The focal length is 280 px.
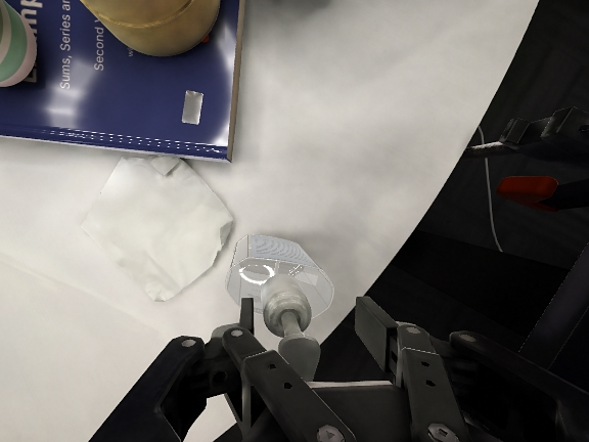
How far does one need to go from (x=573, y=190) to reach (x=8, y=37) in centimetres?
47.6

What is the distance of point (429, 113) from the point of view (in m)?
0.30

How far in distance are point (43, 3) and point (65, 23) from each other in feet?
0.07

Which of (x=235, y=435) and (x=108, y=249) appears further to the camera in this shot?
(x=235, y=435)

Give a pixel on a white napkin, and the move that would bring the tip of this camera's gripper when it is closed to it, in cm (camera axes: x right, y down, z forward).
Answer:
(153, 224), offset (-14.7, -4.9, 9.7)

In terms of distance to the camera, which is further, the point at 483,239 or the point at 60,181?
the point at 483,239

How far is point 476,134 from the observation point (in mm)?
1108

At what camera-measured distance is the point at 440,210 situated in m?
1.12

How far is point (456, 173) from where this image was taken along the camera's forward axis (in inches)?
43.90

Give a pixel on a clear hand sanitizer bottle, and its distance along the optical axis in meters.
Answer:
[276, 271], 0.183 meters

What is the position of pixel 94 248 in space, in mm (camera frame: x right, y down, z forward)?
(-205, 28, 258)

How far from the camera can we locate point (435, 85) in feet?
0.97

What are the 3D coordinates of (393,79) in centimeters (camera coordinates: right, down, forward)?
(9.1, -13.7, 28.7)

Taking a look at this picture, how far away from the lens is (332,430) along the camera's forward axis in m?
0.07

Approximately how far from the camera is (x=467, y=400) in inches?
4.62

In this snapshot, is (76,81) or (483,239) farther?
(483,239)

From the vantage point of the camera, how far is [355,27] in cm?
27.4

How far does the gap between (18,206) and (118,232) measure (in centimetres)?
10.0

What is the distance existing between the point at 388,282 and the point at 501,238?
457mm
